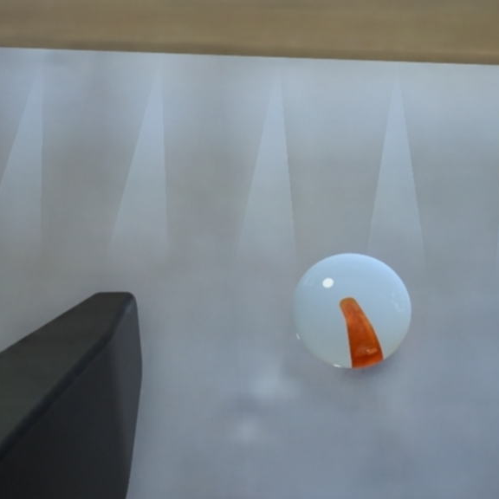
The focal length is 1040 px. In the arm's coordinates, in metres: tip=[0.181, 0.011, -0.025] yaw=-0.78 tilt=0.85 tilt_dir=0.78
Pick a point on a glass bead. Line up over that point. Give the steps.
Glass bead: pixel (364, 308)
Going straight down, the gripper lands at: (355, 430)
Gap right in the picture ≈ 0.001 m
Gap up in the picture ≈ 0.016 m
Picture right, in the arm's axes = (cos(yaw), sin(yaw)) = (cos(-0.78), sin(-0.78)) = (0.711, -0.703)
Picture up, in the arm's axes = (-sin(yaw), cos(yaw)) = (0.703, 0.711)
Move = gap right * picture right + gap up * picture up = 0.001 * (0.711, -0.703) + 0.016 * (0.703, 0.711) = (0.012, 0.011) m
Target = tip + move = (0.181, 0.011) + (0.012, 0.011) = (0.193, 0.022) m
Distance to move = sqrt(0.012^2 + 0.011^2) = 0.016 m
Lined up before moving (within 0.02 m)? 0.016 < 0.02, so yes
